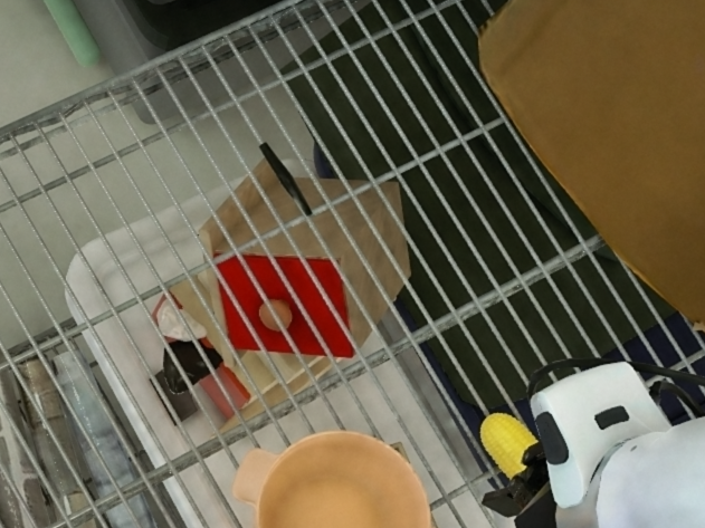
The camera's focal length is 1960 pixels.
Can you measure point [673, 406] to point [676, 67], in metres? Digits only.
0.54
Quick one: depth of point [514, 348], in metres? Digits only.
1.81
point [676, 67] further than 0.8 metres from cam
yep
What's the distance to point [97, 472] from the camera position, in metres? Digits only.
1.88
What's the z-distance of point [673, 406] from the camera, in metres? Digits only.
1.84
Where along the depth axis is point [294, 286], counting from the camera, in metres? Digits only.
1.59
